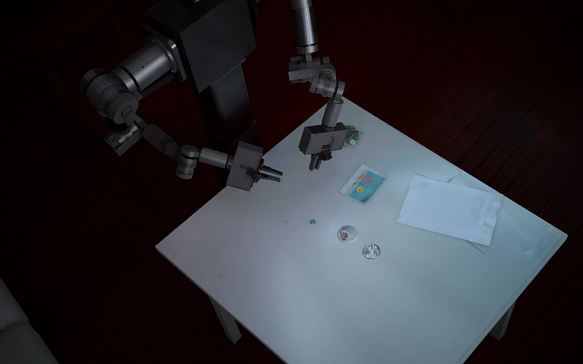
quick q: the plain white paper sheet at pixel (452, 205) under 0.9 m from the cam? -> Nope.
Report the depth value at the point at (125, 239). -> 3.17 m.
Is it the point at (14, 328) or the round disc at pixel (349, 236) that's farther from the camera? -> The point at (14, 328).
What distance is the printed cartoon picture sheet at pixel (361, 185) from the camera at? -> 2.27 m.
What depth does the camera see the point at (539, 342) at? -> 2.64 m.
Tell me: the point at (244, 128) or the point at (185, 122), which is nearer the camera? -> The point at (244, 128).
